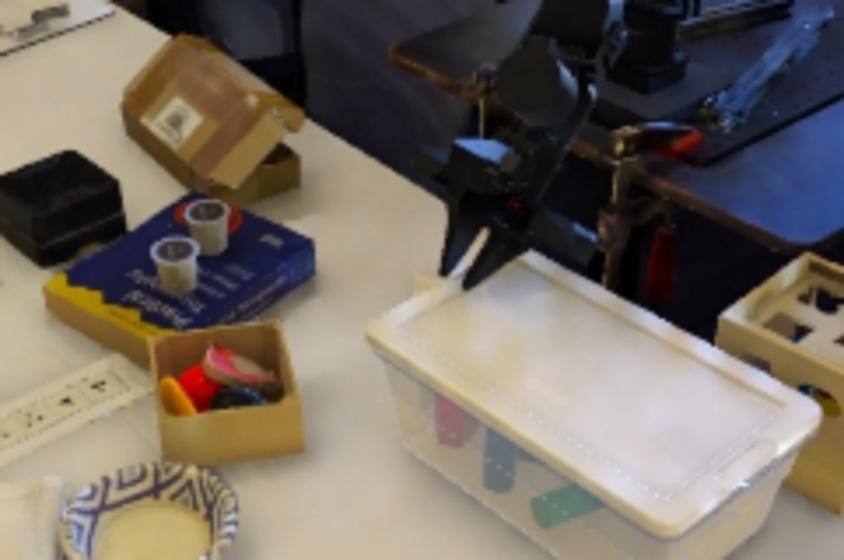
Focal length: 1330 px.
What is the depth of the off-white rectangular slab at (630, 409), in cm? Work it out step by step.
Real size ≈ 33.4 cm
Edge pixels: (417, 295), (759, 479)
Size in pixels = √((759 - 417)² + (479 - 295)²) = 388 px
Distance from the camera = focal length × real size / size in pixels = 1330 × 33.4 / 388 = 114.5 cm
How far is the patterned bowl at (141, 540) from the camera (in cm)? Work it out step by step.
Real size ≈ 15.0 cm
Edge pixels: (60, 525), (237, 525)
Size in pixels = 237 - 60 = 177 px
Distance from the camera = focal length × real size / size in pixels = 1330 × 15.0 / 177 = 112.7 cm
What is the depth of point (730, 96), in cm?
139.1
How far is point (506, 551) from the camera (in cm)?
112.6
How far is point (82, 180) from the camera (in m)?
1.552
